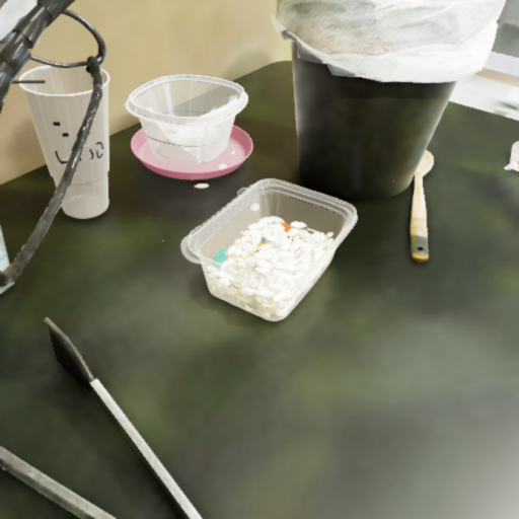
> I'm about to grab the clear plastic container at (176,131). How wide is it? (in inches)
6.1
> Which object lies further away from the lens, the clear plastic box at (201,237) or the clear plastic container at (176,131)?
clear plastic container
